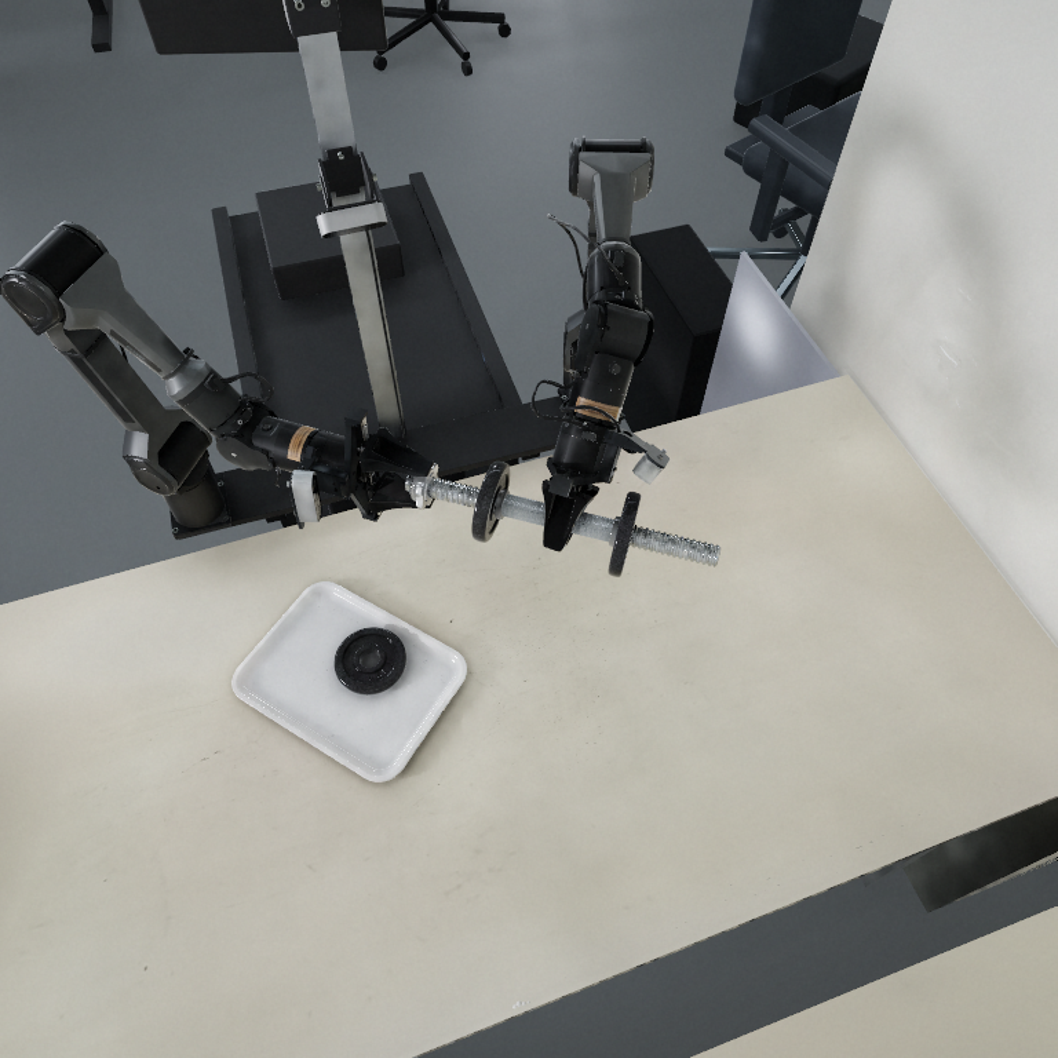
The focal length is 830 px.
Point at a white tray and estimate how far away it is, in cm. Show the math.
Position in the image: (380, 732)
Opposite edges: (307, 742), (389, 613)
Apparent span = √((389 − 307)² + (742 − 613)²) = 153 px
True span ≈ 19.9 cm
Distance from the camera = focal length × true span ÷ apparent span = 830 × 19.9 ÷ 153 = 108.0 cm
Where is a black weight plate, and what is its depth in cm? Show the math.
Position in the image: (390, 653)
Opposite edges: (344, 687), (396, 635)
Apparent span = √((396 − 344)² + (687 − 635)²) = 74 px
True span ≈ 9.5 cm
Distance from the camera = focal length × true span ÷ apparent span = 830 × 9.5 ÷ 74 = 106.6 cm
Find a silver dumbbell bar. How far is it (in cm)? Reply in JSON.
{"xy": [697, 551], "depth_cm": 87.2}
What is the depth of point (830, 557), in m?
1.20
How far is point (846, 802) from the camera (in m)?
1.00
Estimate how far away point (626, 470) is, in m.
1.29
